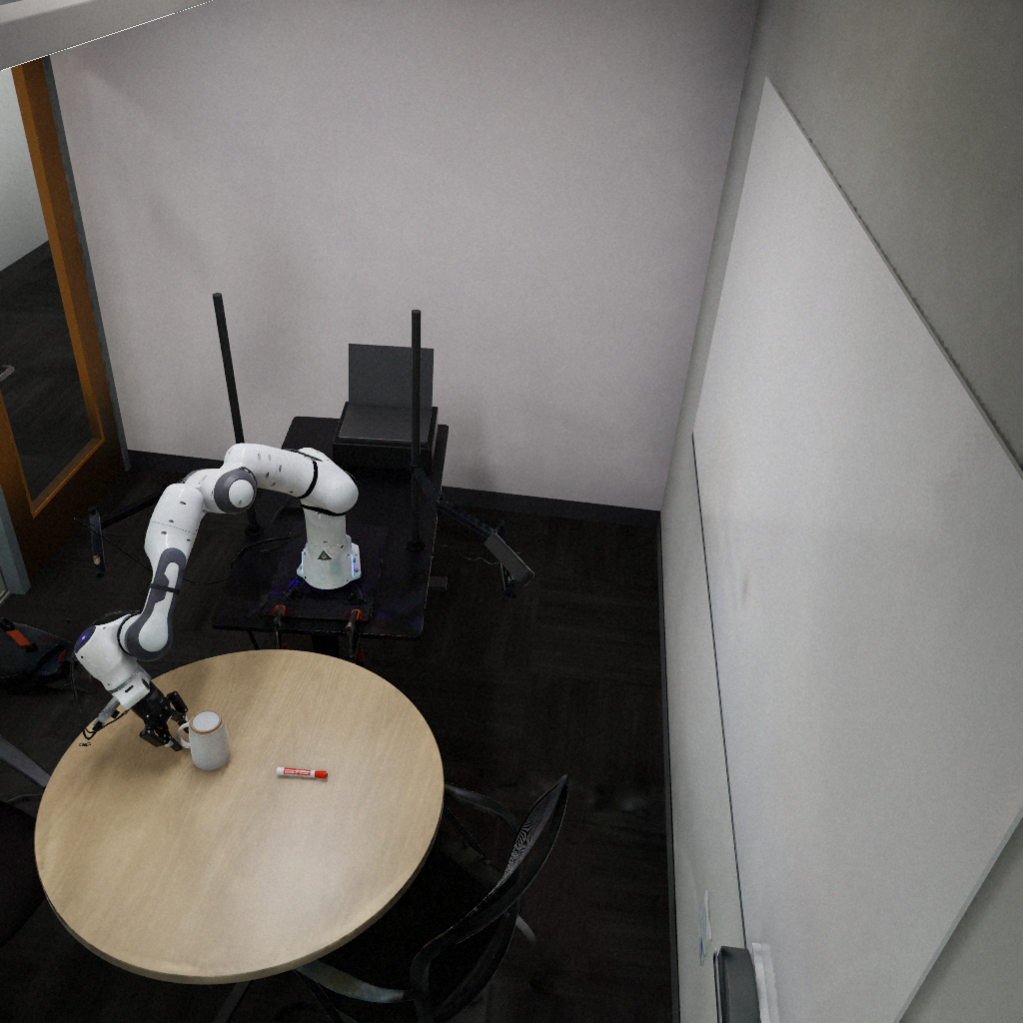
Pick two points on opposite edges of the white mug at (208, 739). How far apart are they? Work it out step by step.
True size ≈ 10.1 cm
Edges: (191, 753), (225, 727)
Apparent size = sqrt((225 - 191)^2 + (753 - 727)^2) = 43 px
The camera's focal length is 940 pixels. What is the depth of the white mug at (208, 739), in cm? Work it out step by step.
Distance from the camera = focal length * true size / apparent size = 940 * 10.1 / 43 = 220.8 cm
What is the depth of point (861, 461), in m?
1.46
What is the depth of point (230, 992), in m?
2.54
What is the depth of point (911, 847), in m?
1.11
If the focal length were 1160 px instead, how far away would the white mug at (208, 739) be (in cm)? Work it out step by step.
Distance from the camera = focal length * true size / apparent size = 1160 * 10.1 / 43 = 272.5 cm
